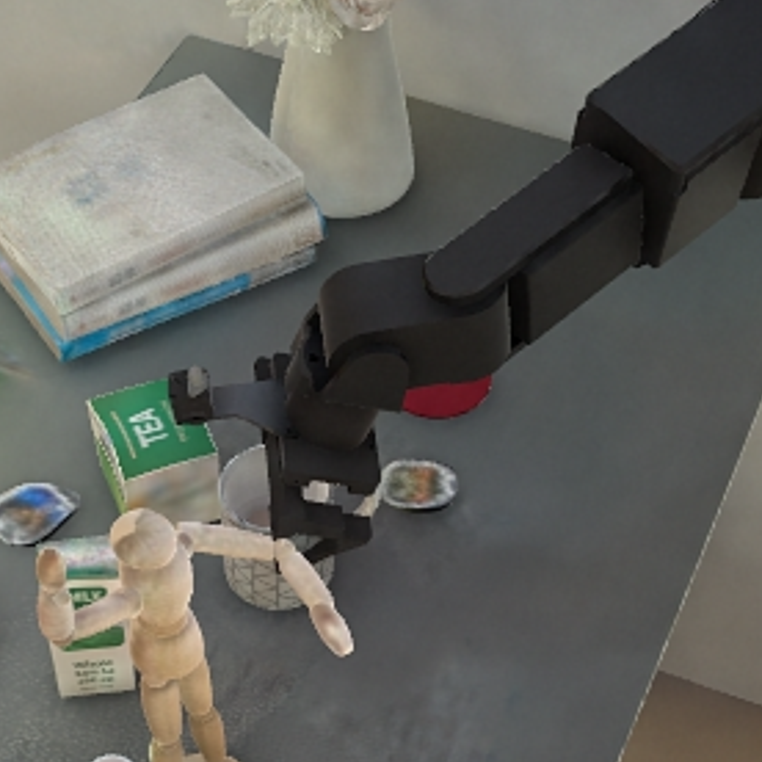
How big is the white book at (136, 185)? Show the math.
Actual size ≈ 23.1 cm
Edges: (6, 249), (255, 127)
Apparent size = sqrt((255 - 6)^2 + (249 - 127)^2) = 277 px
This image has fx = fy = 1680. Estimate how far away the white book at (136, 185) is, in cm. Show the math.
Distance from the camera = focal length * actual size / apparent size = 1680 * 23.1 / 277 = 140.1 cm
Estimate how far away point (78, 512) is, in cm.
124.2
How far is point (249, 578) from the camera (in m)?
1.17
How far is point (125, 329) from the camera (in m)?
1.32
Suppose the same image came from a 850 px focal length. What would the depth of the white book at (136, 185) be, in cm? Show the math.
Distance from the camera = focal length * actual size / apparent size = 850 * 23.1 / 277 = 70.9 cm
